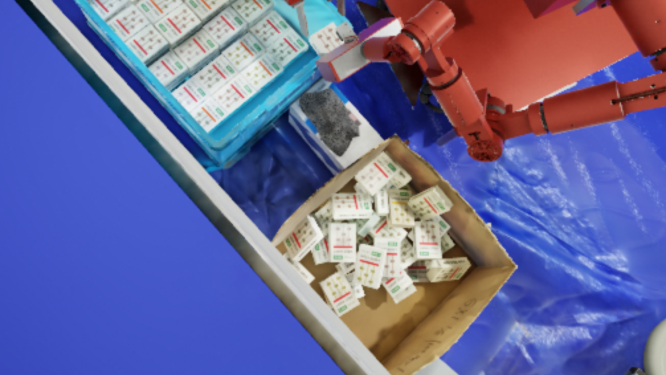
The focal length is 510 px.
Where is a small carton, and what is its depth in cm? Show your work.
Pixel: (367, 259)
Edge pixels: (365, 286), (373, 246)
Span in pixels = √((373 - 365)² + (286 - 246)²) = 41 px
Actual span ≈ 9.6 cm
Distance = focal length · actual span / span in pixels = 510 · 9.6 / 41 = 119.4 cm
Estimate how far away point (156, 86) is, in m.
1.106
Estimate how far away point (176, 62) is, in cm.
129.9
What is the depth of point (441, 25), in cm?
79.8
